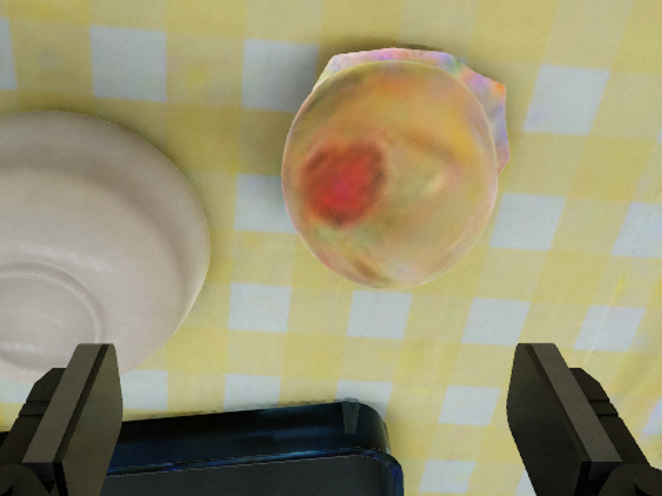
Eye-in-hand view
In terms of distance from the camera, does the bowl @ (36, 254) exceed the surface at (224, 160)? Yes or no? No
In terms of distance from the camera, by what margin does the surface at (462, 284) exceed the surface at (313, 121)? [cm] 9.7 cm
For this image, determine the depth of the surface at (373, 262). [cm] 23.0 cm
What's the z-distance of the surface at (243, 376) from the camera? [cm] 34.5 cm
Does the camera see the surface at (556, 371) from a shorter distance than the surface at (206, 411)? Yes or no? Yes
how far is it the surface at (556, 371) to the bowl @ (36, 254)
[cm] 17.4 cm
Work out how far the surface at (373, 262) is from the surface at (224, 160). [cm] 8.6 cm
